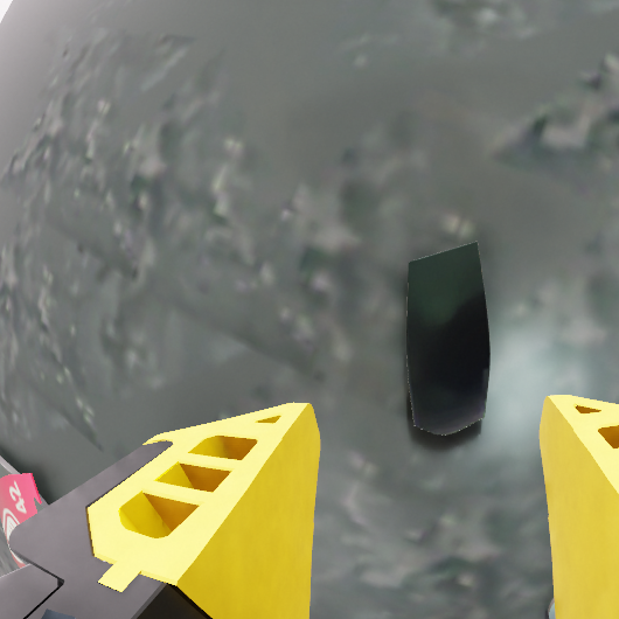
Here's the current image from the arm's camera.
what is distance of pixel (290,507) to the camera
Roughly 7.6 centimeters.

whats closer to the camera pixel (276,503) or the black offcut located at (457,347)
Closer: pixel (276,503)

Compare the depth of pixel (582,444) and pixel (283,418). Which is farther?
Pixel (283,418), I'd say.

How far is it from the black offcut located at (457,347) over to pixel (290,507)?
It comes to 7.5 centimeters.

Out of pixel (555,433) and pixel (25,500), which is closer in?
Should be pixel (555,433).

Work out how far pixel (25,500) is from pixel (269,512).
About 24.2 centimeters apart.

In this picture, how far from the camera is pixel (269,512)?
That's 6.5 centimeters.

